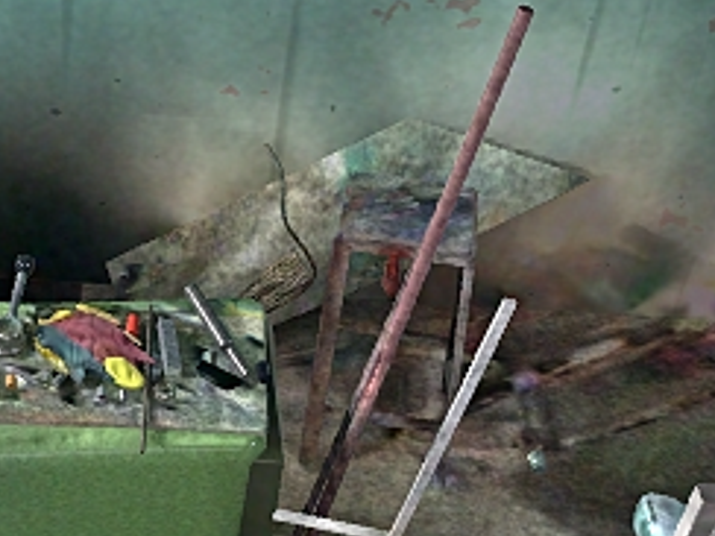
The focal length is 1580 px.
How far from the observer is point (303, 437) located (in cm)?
406.1

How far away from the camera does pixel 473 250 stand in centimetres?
378.6

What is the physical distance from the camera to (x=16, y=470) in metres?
2.517

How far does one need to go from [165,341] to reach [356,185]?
1309 mm

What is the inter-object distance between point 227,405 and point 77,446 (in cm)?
25.7

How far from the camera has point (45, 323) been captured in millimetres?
2689

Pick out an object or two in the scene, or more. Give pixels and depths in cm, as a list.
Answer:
- stool (376, 203): 385.9 cm

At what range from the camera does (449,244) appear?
12.383 ft

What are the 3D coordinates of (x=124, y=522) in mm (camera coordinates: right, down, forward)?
(-390, 427, 2637)

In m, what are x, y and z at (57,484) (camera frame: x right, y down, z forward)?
(-0.488, 0.353, 2.553)

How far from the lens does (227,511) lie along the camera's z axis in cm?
265.2

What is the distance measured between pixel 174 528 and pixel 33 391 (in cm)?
33.7

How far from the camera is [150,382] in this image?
2.632m

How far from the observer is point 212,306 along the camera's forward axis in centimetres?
281.4
